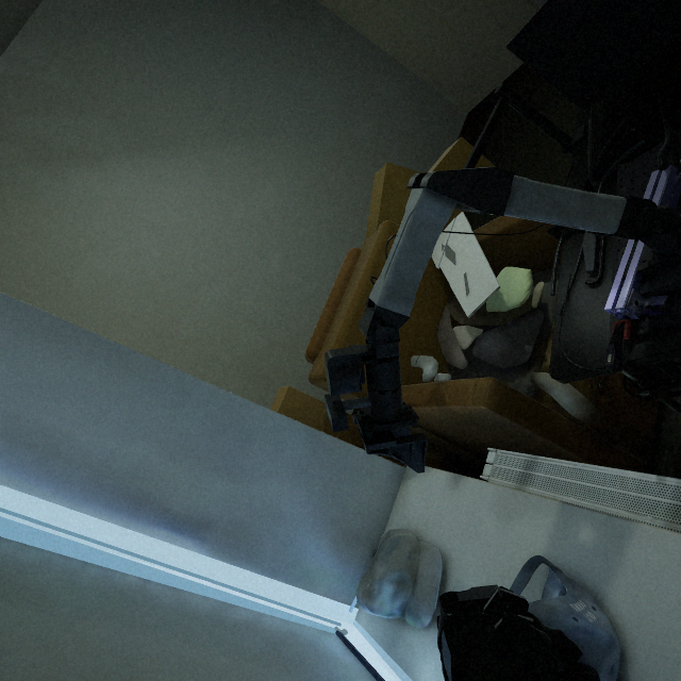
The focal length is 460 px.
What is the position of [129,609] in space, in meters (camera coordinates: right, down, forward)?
(-0.355, 0.452, 0.775)

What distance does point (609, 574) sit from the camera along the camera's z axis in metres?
0.644

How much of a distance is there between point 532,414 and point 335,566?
65.8 centimetres

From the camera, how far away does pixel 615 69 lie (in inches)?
40.21

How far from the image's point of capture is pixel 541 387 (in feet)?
4.336

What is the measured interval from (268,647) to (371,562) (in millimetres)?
303

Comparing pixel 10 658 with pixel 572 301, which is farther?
pixel 572 301

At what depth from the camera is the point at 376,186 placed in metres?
2.008

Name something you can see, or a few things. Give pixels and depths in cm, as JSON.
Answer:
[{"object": "light grey cap", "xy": [403, 555], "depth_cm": 99.2}]

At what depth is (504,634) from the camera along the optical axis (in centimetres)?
54.2

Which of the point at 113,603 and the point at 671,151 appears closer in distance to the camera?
the point at 113,603

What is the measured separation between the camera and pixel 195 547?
1005 mm

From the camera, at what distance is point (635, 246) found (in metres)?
0.840

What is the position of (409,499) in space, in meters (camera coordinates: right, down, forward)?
(0.170, 0.395, 1.142)

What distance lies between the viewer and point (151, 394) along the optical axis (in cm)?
100.3

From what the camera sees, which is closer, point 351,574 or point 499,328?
point 351,574

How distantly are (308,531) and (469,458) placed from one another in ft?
3.548

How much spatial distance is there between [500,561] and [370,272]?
1180mm
